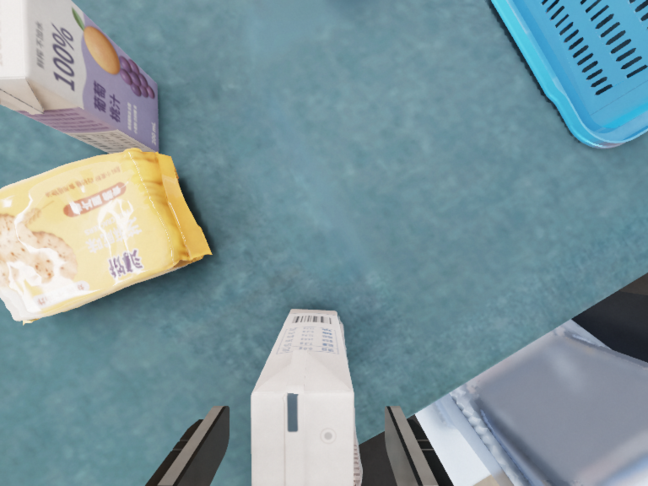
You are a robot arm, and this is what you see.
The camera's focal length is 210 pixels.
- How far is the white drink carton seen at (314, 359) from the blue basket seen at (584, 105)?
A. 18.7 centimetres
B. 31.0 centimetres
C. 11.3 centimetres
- B.
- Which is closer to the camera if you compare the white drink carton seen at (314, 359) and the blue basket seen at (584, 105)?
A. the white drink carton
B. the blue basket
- A.
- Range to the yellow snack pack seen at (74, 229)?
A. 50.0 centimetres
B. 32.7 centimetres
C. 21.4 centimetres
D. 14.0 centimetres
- D.
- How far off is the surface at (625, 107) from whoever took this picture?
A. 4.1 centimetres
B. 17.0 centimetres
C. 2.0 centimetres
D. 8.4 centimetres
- B.
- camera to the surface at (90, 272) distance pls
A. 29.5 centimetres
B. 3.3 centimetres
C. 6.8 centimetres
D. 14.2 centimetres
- D.
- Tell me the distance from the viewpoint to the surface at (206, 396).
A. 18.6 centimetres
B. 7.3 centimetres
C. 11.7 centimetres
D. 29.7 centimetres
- A.
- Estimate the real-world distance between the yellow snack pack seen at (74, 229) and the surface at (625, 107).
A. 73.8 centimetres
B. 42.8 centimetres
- B.
